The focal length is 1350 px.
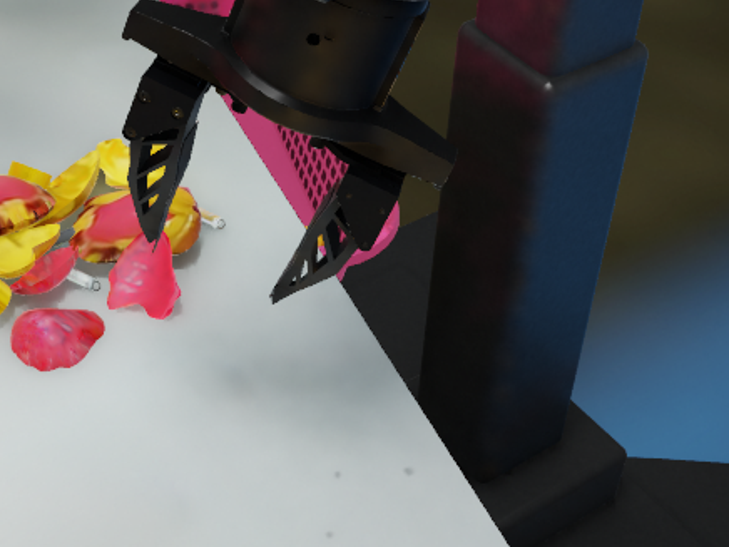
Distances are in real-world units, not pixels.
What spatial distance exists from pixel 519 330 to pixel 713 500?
40.3 cm

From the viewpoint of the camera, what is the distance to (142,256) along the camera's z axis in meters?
0.748

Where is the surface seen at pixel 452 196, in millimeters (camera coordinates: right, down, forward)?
(79, -69, 1217)

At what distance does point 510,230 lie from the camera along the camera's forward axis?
3.810ft

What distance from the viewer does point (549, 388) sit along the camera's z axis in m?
1.342

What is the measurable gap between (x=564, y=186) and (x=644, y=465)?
501 millimetres

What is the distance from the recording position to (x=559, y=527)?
4.696 ft

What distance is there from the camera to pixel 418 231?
1803mm

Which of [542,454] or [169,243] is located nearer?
[169,243]

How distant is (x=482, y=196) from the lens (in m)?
1.178

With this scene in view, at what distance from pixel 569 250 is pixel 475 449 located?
10.17 inches

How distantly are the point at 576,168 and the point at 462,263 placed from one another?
162 millimetres

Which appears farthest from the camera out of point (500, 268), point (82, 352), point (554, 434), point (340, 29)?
point (554, 434)

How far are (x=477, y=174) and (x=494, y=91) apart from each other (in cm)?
9.1

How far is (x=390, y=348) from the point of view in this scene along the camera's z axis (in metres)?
1.634

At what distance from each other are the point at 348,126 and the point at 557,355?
79.6 cm

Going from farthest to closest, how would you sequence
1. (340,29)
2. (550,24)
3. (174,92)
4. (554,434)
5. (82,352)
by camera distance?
(554,434) > (550,24) > (82,352) > (174,92) > (340,29)

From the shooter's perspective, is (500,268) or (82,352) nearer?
(82,352)

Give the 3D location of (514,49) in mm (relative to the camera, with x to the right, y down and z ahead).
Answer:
(120, -179, 1080)

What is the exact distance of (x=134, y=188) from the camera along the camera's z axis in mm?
608

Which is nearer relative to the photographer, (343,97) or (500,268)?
(343,97)

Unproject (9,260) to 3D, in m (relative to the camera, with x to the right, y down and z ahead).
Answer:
(-0.201, -0.008, 0.760)

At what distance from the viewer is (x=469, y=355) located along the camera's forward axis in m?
1.299
